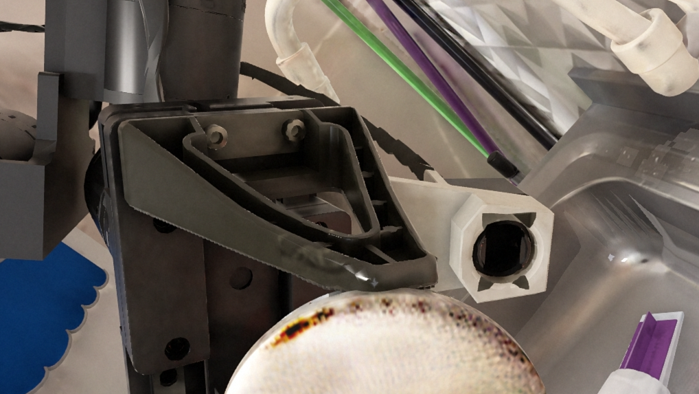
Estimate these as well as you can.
Of the pair the steel sink bowl at (562, 236) and the green broom handle at (351, 20), the one farther out is the green broom handle.
Of the pair the purple broom handle at (396, 25) and the point at (84, 84), the one farther out is the purple broom handle at (396, 25).
Of the pair the black-capped pole at (509, 172) and the point at (643, 12), the one farther out is the black-capped pole at (509, 172).
Of the pair the point at (148, 167) and the black mop handle at (439, 36), the one farther out is the black mop handle at (439, 36).
Of the pair the point at (480, 70) and the point at (334, 366), the one farther out is the point at (480, 70).
In this image, the depth of the point at (667, 152) is roughly 58.3 centimetres.
The black mop handle at (439, 36) and the purple broom handle at (396, 25) sit about 7.4 centimetres from each other.
